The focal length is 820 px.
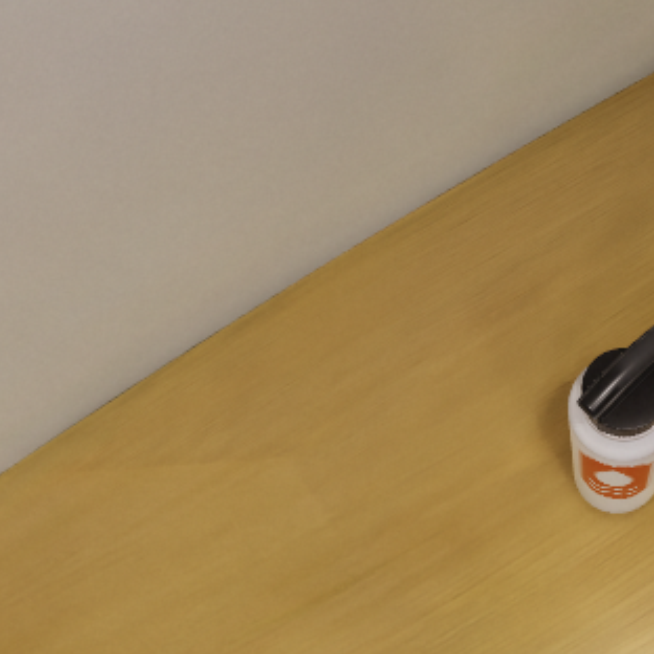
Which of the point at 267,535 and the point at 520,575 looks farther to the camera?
the point at 267,535

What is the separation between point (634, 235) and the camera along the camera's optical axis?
0.896m

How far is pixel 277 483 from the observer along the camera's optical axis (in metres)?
0.900

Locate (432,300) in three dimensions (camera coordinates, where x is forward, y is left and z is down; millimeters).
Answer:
(939, -122, -31)

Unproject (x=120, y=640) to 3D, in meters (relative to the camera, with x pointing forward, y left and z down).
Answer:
(0.874, 0.240, 0.358)

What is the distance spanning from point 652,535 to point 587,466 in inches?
6.25

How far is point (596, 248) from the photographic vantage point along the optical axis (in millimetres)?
904

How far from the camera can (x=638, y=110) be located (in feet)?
3.176

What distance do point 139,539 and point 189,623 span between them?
122mm

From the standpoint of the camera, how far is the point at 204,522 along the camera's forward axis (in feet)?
2.972

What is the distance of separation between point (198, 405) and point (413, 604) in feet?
1.171

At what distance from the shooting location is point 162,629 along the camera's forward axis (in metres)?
0.864

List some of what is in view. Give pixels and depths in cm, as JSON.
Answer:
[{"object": "white water bottle", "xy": [636, 476], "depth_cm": 64.9}]

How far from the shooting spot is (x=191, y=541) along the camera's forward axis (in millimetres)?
901

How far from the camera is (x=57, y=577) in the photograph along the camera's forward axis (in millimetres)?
934

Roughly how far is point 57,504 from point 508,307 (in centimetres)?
60.2
